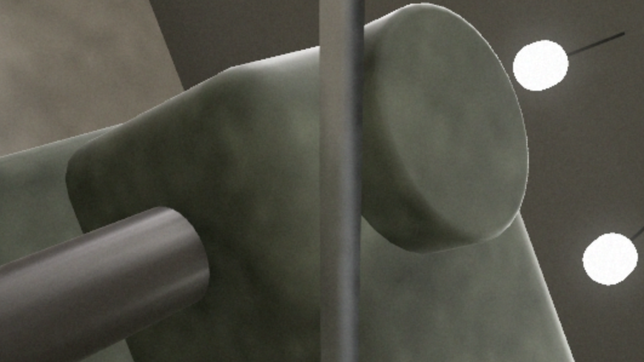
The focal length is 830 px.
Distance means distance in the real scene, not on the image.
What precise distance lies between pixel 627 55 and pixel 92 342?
5.489ft

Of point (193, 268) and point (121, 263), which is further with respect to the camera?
point (193, 268)

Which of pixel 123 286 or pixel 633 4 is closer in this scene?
pixel 123 286

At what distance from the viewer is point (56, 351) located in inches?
19.75

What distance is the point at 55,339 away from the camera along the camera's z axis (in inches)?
19.63

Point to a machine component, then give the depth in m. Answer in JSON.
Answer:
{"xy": [158, 258], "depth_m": 0.558}

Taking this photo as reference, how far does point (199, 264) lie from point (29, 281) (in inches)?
4.73

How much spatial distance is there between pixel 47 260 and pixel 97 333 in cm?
5.5

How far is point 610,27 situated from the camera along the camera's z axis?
1920 mm

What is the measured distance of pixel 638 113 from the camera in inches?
76.10

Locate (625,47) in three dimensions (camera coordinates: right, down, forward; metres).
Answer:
(0.698, -0.307, 1.911)

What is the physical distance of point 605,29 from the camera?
6.328 feet

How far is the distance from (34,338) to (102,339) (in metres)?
0.052

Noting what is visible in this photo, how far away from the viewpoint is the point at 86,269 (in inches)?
20.65

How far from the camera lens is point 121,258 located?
0.542m

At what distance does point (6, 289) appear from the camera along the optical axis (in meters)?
0.491

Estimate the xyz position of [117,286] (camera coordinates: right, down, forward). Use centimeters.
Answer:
(-13.0, 6.7, 53.2)
